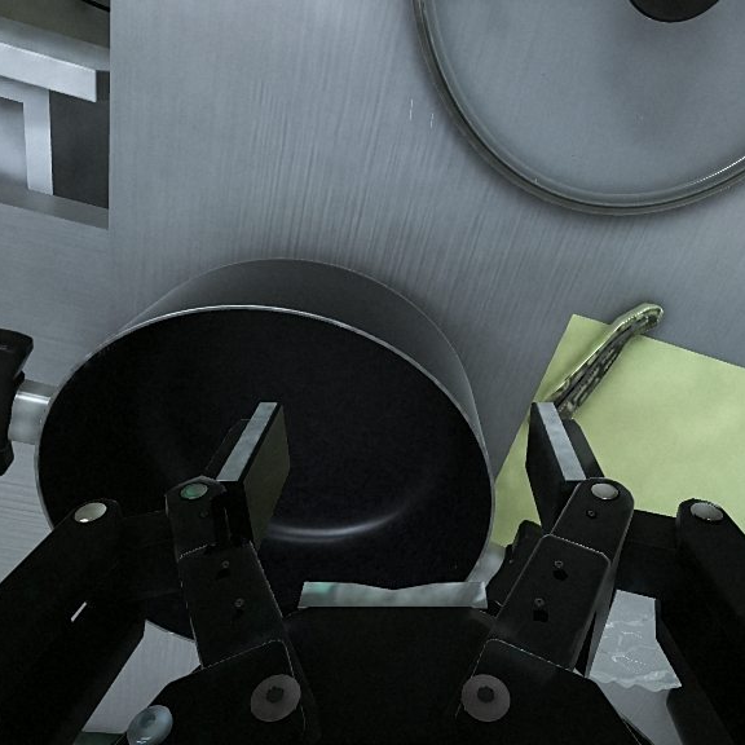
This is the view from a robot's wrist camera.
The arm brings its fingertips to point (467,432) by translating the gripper 1.3 in right, 4.5 in down and 7.0 in forward.
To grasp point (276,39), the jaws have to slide left.
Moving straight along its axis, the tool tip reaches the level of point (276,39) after 7.2 in.
